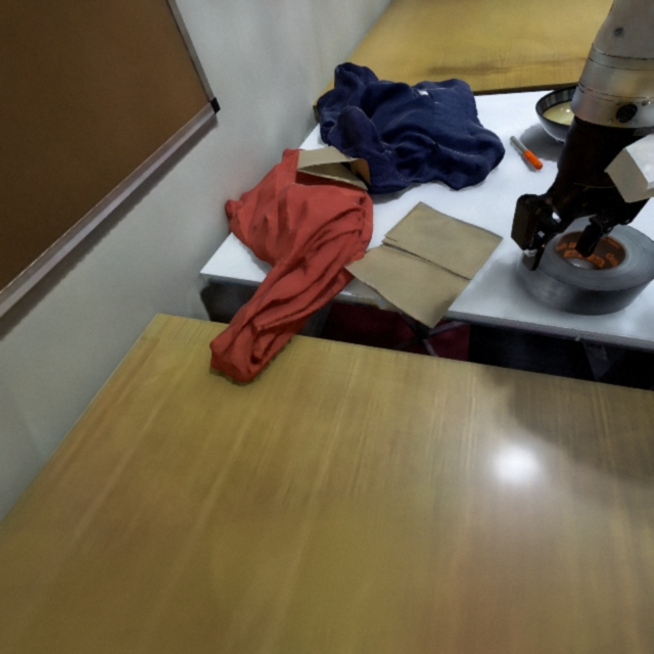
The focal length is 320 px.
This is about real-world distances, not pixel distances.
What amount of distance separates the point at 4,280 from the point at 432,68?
124.4cm

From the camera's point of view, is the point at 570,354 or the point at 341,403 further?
the point at 570,354

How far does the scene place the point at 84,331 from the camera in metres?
0.467

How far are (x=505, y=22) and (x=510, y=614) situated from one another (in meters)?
1.694

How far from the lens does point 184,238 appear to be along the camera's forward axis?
618 millimetres

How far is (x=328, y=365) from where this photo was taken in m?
0.447

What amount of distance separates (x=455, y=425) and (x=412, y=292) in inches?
8.09

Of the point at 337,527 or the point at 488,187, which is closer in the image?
the point at 337,527

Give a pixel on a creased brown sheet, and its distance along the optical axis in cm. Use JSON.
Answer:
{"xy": [391, 267], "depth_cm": 52.1}

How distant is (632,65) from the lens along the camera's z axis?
0.237m

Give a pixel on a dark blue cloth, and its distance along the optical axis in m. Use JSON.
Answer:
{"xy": [446, 129], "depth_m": 0.663}

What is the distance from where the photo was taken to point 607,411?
34.6 cm

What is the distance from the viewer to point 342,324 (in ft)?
4.604

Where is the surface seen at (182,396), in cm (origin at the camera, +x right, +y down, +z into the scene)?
(-20.7, 10.0, 46.1)

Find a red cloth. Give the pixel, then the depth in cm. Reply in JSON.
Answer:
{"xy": [280, 230], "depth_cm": 55.3}

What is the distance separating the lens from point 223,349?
0.440 meters

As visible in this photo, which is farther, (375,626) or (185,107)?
(185,107)

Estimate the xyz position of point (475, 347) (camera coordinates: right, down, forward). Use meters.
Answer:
(0.562, 0.079, 1.217)

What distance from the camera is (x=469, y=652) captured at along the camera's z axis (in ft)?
0.850

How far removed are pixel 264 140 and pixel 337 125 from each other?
20.0 cm
